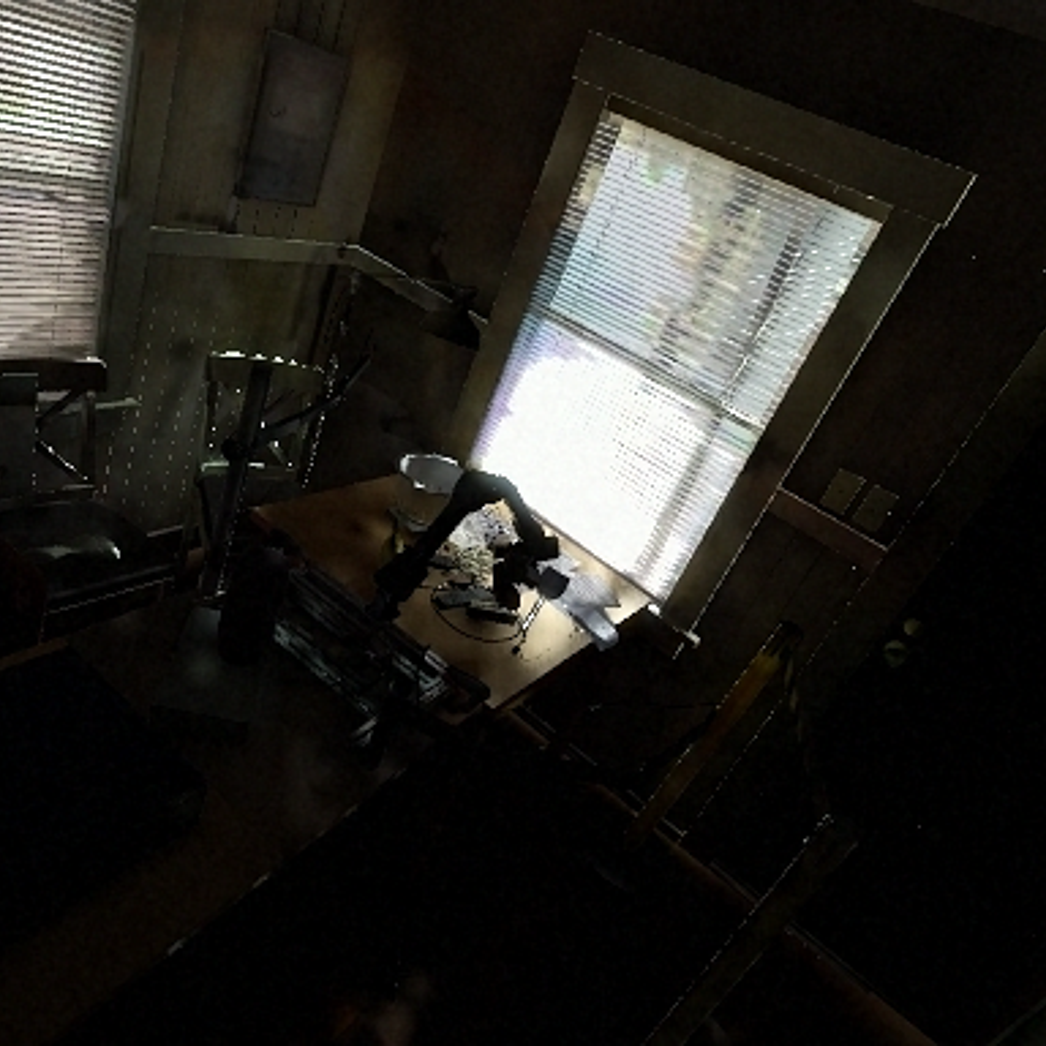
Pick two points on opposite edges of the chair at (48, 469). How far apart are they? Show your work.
True size ≈ 71.1 cm
Endpoints: (6, 359), (103, 611)
Size in pixels = √((103 - 6)² + (611 - 359)²) = 270 px
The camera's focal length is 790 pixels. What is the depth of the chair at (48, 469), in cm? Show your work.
Depth = focal length · true size / size in pixels = 790 · 71.1 / 270 = 208.0 cm
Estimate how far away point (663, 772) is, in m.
2.74
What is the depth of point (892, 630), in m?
2.23
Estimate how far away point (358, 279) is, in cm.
275.1
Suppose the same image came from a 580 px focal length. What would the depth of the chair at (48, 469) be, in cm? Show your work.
Depth = focal length · true size / size in pixels = 580 · 71.1 / 270 = 152.7 cm
